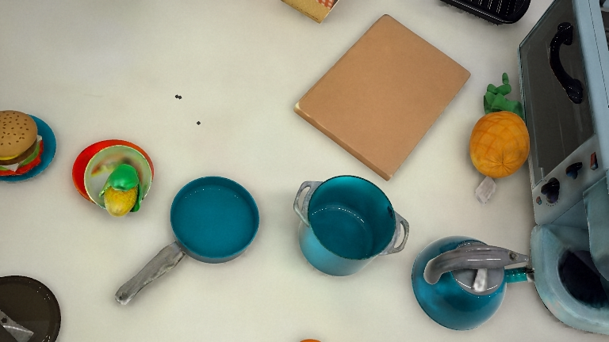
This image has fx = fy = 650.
From where this photo was taken, how far away is the brown cutting board @ 390,93? Answer: About 39 inches.
Please report the distance between the lens and the teal pot @ 337,227. Answer: About 35 inches.
Checking: how far is the orange plush @ 503,140 from my camera right now? Answer: About 36 inches.
quick check: the surface at 520,9 or the surface at 497,226 closer to cam? Answer: The surface at 497,226.
For this image, determine the depth of the surface at 430,277. Answer: About 32 inches.
Taking depth into account, what's the distance between the teal kettle @ 444,293 and the surface at 241,195? Answer: About 11 inches.
